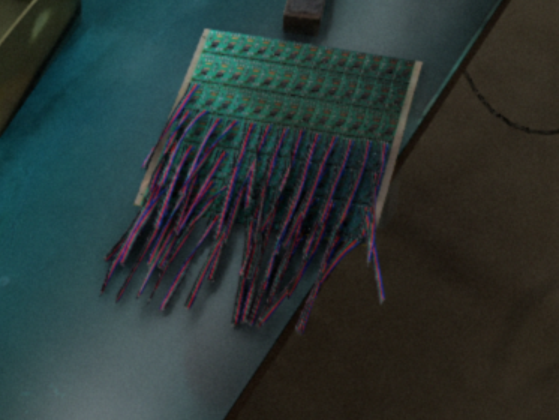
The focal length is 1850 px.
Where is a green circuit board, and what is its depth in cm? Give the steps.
Position in the image: (316, 120)
Opposite edges: (148, 165), (383, 203)
Span in the image = √((383 - 148)² + (203 - 165)²) = 238 px
Physical span ≈ 16.6 cm
Depth = focal length × physical span / span in the image = 1850 × 16.6 / 238 = 129.0 cm
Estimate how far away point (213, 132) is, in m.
1.324
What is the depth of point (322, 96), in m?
1.347
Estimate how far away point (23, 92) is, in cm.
135.2
